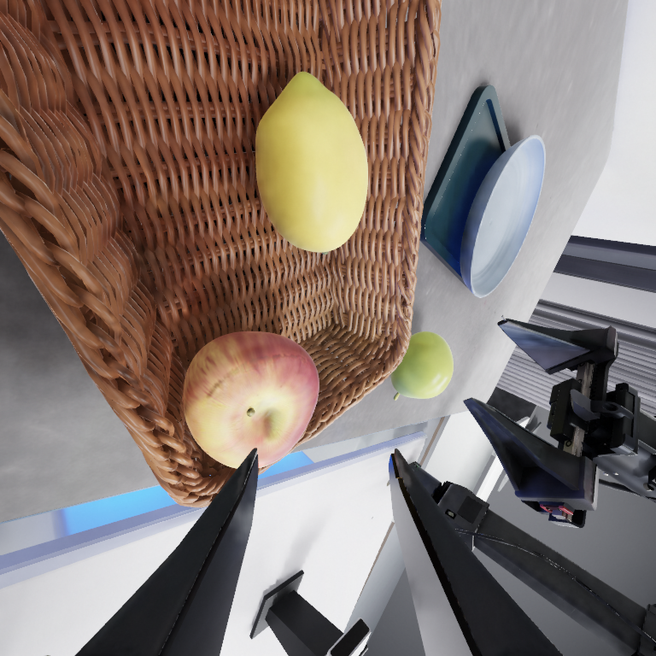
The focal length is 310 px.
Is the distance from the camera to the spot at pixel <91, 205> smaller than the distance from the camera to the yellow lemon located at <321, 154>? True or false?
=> True
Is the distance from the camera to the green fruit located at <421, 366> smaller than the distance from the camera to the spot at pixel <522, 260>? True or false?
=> True
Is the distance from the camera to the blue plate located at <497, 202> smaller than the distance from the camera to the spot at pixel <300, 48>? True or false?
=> False
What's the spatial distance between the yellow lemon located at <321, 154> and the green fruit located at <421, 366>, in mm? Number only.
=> 260
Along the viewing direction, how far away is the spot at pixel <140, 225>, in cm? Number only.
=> 14.2
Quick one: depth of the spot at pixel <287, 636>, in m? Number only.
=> 0.349
